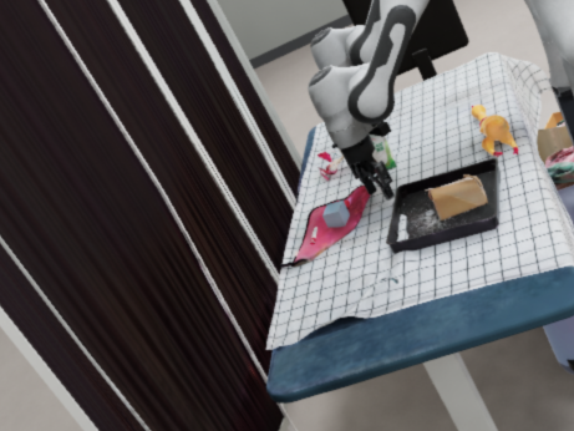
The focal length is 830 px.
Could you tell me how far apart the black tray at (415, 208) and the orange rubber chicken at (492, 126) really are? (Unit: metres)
~0.31 m
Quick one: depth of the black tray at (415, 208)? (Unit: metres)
~2.20 m
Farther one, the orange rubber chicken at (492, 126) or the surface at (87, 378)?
the orange rubber chicken at (492, 126)
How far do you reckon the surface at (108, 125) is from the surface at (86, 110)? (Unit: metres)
~0.08 m
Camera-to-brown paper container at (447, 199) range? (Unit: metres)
~2.06 m
